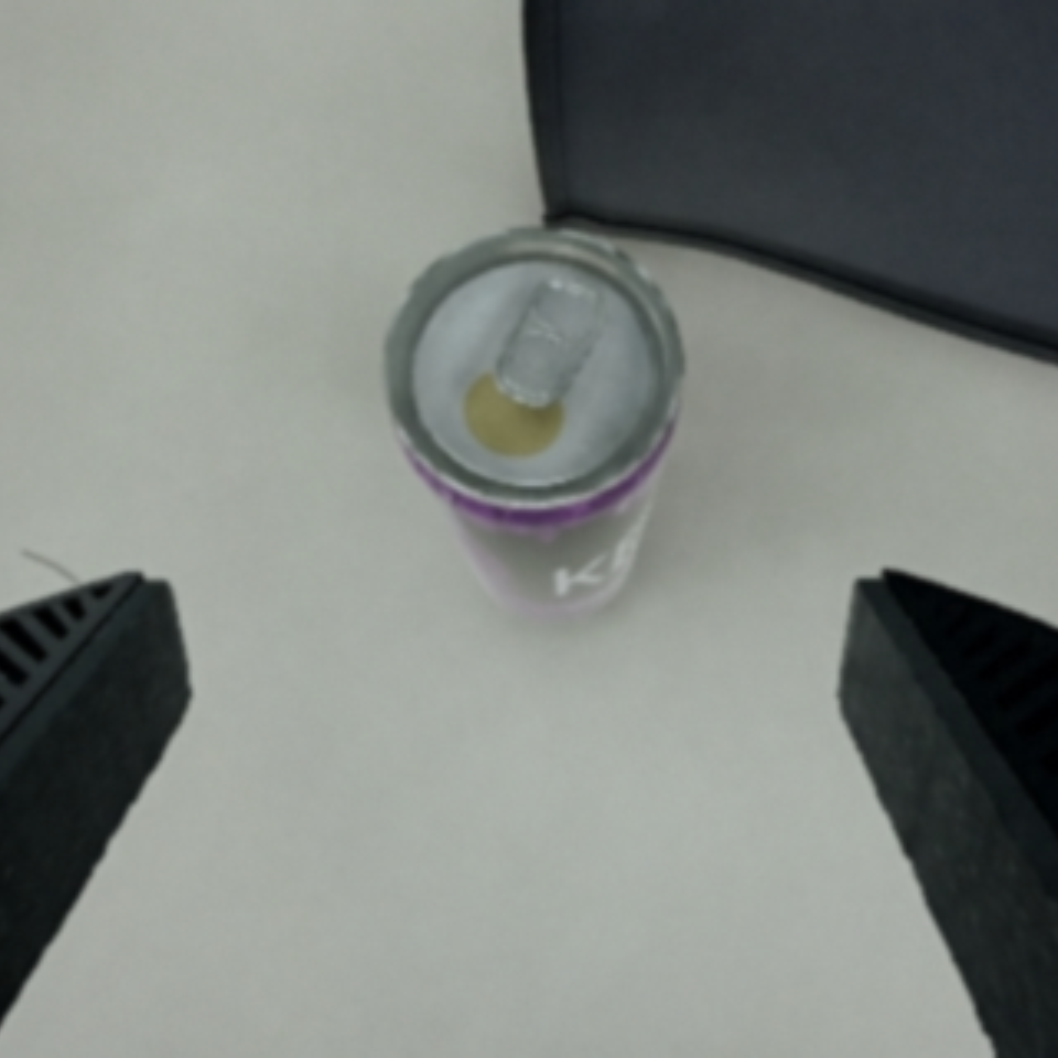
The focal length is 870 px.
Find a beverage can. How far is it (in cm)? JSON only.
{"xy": [487, 368], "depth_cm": 16.1}
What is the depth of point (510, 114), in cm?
34.7
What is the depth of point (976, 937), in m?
0.085
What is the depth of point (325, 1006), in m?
0.272
